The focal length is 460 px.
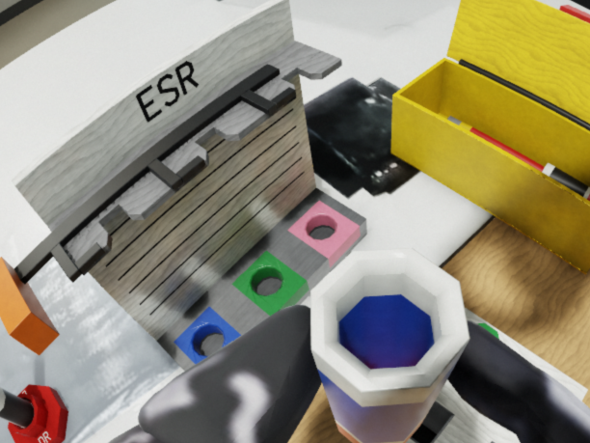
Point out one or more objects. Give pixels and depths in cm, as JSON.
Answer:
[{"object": "blue vial", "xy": [410, 316], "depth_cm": 6.9}, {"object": "holder", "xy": [47, 421], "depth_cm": 30.3}, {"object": "rod", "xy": [4, 409], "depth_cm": 26.5}, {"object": "rack", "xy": [213, 225], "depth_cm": 30.9}]

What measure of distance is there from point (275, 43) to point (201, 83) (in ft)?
0.181

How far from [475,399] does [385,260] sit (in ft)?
0.089

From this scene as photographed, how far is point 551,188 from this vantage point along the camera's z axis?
29.5 cm

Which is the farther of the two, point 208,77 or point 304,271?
point 304,271

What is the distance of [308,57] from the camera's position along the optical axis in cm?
25.7

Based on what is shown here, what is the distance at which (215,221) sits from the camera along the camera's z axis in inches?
12.14

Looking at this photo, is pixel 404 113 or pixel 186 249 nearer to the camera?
pixel 186 249

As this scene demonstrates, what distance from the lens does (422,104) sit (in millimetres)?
409

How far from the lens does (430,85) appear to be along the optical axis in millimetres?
399

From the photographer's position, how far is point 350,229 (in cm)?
35.4

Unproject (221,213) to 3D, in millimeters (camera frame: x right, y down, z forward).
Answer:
(-50, -5, 309)

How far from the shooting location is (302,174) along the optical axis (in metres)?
0.358

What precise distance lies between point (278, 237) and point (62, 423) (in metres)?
0.232

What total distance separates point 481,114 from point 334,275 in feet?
1.302

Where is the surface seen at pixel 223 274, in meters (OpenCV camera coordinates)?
(-0.055, 0.040, 0.346)

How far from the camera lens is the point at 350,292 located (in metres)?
0.061

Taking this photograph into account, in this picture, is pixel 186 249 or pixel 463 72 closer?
pixel 186 249
